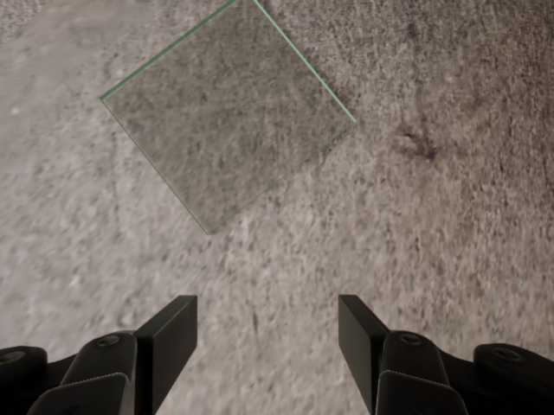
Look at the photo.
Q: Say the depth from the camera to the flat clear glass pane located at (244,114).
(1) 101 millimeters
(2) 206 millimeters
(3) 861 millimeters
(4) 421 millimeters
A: 2
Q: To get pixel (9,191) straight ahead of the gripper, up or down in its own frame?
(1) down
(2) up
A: 2
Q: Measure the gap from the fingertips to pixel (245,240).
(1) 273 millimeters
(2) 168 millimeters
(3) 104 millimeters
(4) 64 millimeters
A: 3
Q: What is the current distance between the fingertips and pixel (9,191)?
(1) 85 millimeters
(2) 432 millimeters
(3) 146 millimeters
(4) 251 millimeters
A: 4
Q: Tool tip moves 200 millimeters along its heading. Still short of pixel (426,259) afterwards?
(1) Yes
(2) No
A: 2
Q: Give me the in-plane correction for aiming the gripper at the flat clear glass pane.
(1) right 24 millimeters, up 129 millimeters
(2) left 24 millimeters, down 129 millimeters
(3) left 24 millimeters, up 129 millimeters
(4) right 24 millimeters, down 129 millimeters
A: 3
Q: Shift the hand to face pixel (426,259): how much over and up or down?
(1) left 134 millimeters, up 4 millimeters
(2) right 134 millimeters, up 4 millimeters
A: 2
